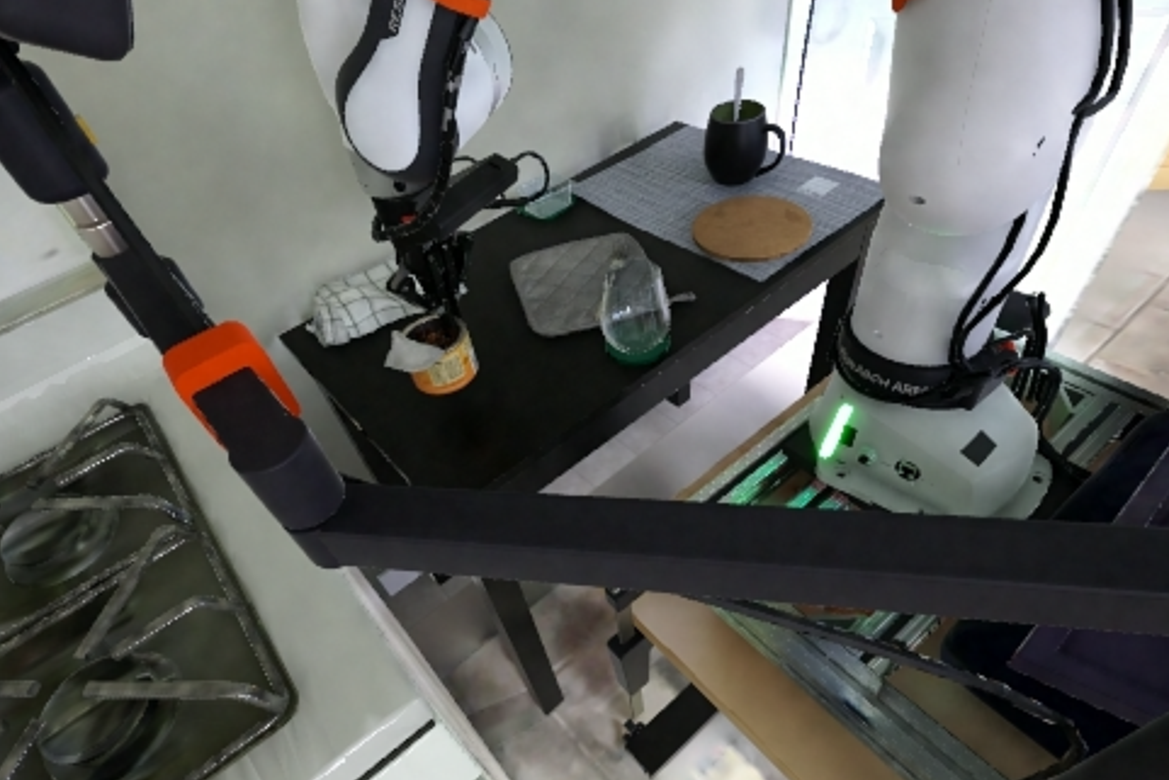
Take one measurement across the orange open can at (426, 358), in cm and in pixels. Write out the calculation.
True size ≈ 9.8 cm
Edges: (395, 369), (471, 343)
Size in the image = √((471 − 395)² + (369 − 343)²) = 80 px
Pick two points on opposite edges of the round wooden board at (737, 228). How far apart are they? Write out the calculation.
True size ≈ 17.8 cm
Edges: (693, 228), (811, 228)
Size in the image = 811 − 693 = 118 px
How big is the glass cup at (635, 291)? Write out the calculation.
True size ≈ 11.9 cm
Edges: (635, 258), (635, 351)
Size in the image = 351 − 258 = 93 px
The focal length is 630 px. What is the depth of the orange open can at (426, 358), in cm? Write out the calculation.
Depth = focal length × true size ÷ size in the image = 630 × 9.8 ÷ 80 = 77.2 cm
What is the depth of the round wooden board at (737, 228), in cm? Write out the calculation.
Depth = focal length × true size ÷ size in the image = 630 × 17.8 ÷ 118 = 95.0 cm
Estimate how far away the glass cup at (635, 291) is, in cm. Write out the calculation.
Depth = focal length × true size ÷ size in the image = 630 × 11.9 ÷ 93 = 80.6 cm
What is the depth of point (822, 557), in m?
0.161
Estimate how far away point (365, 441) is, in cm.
115.7
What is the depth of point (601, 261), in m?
0.991
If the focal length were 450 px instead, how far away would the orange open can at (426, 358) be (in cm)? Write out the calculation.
Depth = focal length × true size ÷ size in the image = 450 × 9.8 ÷ 80 = 55.1 cm
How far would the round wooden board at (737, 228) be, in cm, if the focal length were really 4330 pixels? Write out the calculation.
Depth = focal length × true size ÷ size in the image = 4330 × 17.8 ÷ 118 = 653.2 cm
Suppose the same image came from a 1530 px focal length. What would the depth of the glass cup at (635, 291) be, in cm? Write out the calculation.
Depth = focal length × true size ÷ size in the image = 1530 × 11.9 ÷ 93 = 195.8 cm
